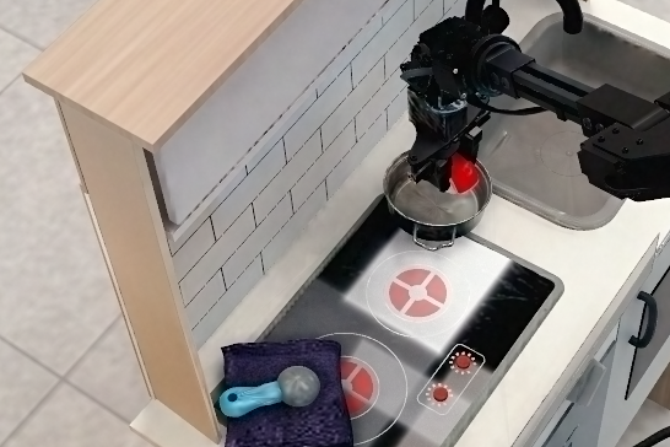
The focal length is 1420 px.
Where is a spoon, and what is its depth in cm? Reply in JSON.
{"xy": [307, 383], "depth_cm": 117.4}
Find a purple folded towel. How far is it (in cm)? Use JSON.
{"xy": [252, 445], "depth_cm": 115.8}
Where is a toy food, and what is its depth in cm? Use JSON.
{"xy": [463, 170], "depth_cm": 125.8}
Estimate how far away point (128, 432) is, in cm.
195.4
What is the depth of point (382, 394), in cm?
119.3
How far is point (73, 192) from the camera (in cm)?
221.9
